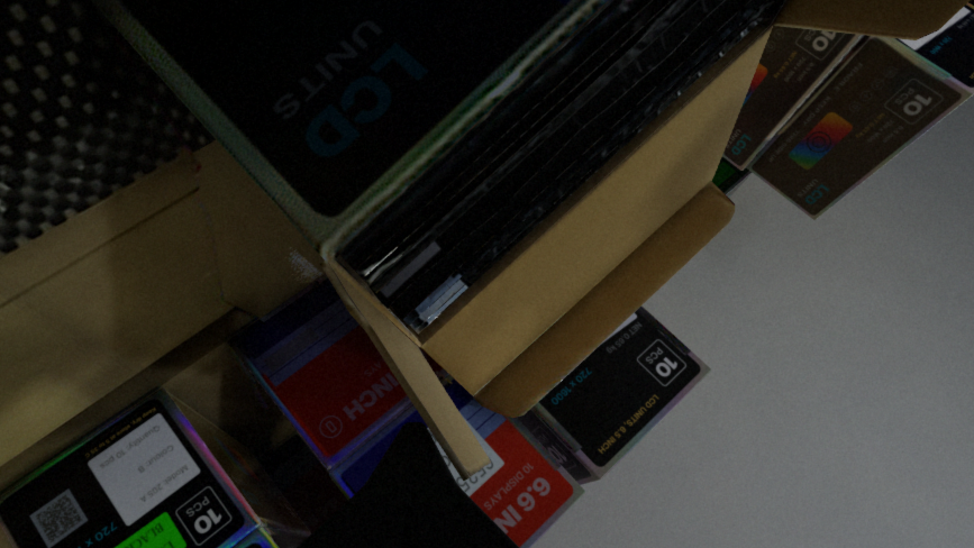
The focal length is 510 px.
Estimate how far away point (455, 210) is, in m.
0.13
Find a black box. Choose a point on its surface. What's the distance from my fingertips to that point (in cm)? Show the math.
Where the fingertips would meet: at (414, 444), depth: about 11.8 cm
Black box: at (876, 79), depth: about 44.7 cm
Forward = object depth - fingertip depth = 44.7 - 11.8 = 32.9 cm
Right of the fingertips: about 39.9 cm
Down from the fingertips: about -26.0 cm
Straight-line distance = sqrt(forward^2 + right^2 + down^2) = sqrt(32.9^2 + 39.9^2 + (-26.0)^2) = 57.9 cm
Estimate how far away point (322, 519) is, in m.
0.46
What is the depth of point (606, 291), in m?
0.27
